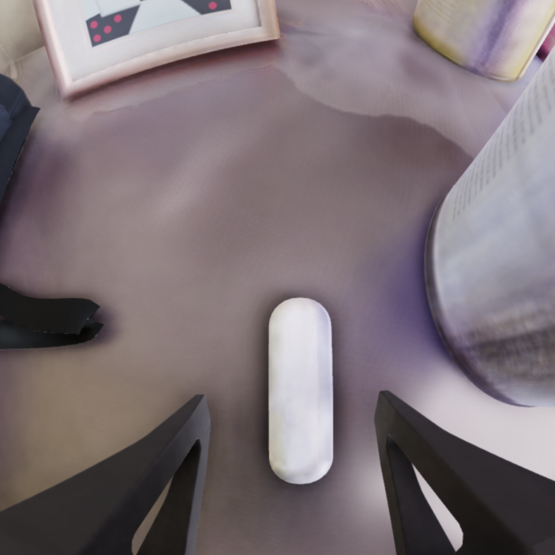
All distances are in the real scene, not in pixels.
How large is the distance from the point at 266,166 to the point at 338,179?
35 millimetres

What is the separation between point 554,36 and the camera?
15.9cm

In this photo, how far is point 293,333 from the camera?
0.12 meters

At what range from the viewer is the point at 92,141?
16.5cm

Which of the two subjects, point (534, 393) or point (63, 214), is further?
point (63, 214)

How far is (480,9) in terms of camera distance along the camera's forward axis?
0.13m

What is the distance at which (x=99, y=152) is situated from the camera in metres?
0.16

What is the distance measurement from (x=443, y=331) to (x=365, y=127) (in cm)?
11.0

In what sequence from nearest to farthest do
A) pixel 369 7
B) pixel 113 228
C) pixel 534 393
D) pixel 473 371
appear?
1. pixel 534 393
2. pixel 473 371
3. pixel 113 228
4. pixel 369 7

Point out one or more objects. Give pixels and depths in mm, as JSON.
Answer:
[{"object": "white small case", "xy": [293, 436], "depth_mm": 106}]

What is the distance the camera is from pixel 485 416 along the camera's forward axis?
0.391 feet

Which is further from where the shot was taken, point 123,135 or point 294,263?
point 123,135

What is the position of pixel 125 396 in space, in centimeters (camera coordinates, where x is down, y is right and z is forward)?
(5.1, -6.4, 12.7)

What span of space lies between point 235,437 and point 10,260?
15.2 cm

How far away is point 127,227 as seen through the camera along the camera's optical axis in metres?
0.15

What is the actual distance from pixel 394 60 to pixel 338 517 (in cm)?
25.4

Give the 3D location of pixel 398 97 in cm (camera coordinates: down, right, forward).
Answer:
(-10.5, 7.1, 16.8)

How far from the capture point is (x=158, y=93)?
173mm
